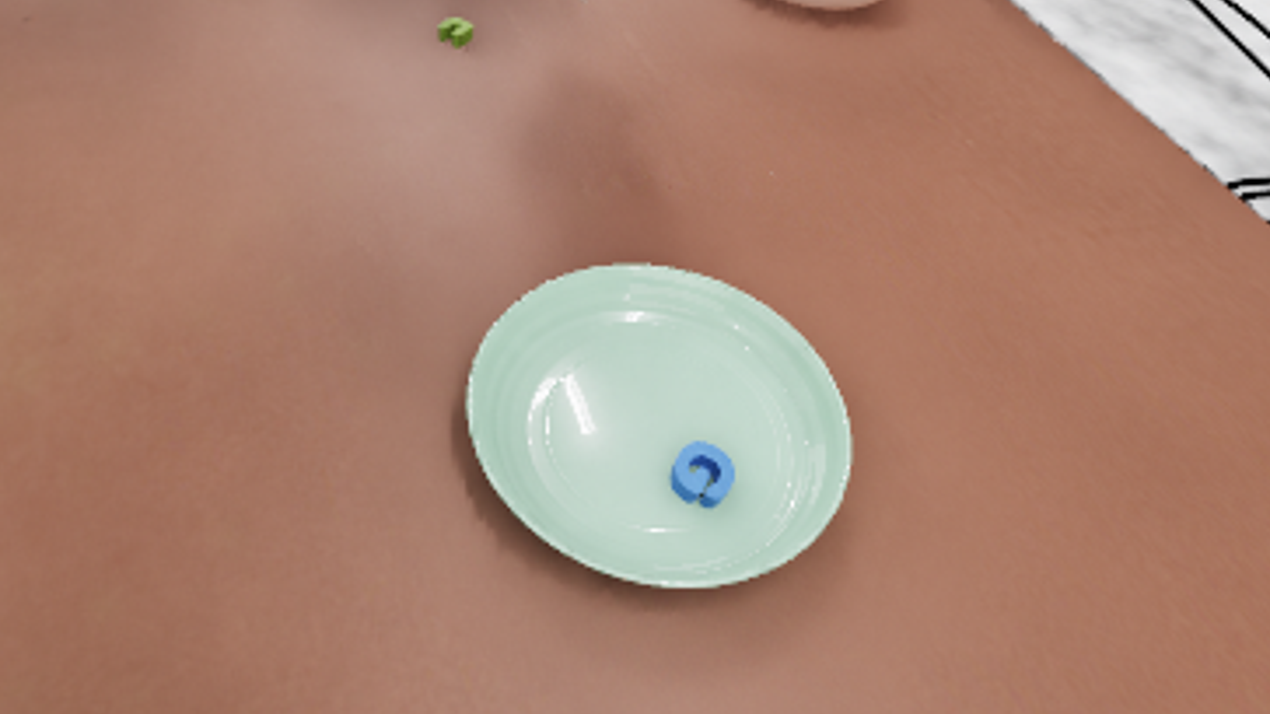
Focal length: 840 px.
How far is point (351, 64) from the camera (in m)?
0.645
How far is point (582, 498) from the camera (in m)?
0.420
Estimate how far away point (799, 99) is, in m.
0.693
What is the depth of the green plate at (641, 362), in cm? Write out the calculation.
Actual size ≈ 19.9 cm
Edges: (469, 427), (849, 427)
Size in the image = 849 - 469 = 380 px
Distance = focal length · actual size / size in the image = 840 · 19.9 / 380 = 44.0 cm
